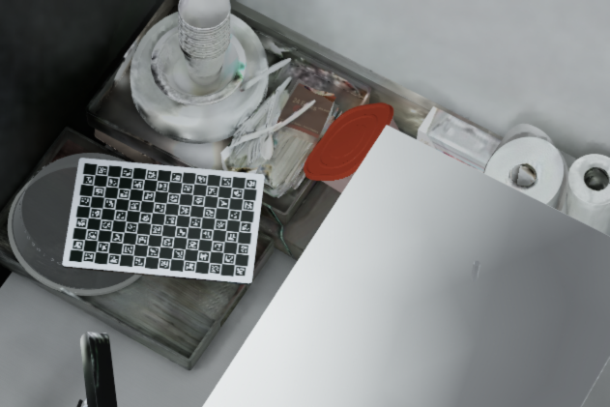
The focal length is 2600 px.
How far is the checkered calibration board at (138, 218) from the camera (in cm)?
414.9
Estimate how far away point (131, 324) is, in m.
4.16
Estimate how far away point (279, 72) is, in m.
4.34
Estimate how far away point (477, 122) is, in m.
4.23
